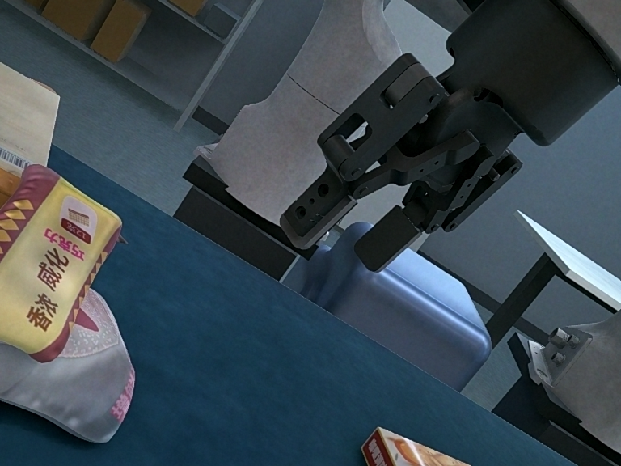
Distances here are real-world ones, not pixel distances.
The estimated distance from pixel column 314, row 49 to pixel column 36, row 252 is 20.2 inches.
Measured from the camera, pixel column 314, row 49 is 32.7 inches away.
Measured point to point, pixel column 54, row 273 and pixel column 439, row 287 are 26.9 inches apart.
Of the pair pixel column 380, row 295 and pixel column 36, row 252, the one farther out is pixel column 380, row 295.
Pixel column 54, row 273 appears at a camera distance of 15.1 inches.
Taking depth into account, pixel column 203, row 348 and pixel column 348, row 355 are 7.5 inches apart.
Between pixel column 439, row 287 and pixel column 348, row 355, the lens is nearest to pixel column 348, row 355.
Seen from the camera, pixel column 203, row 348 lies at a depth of 21.8 inches.
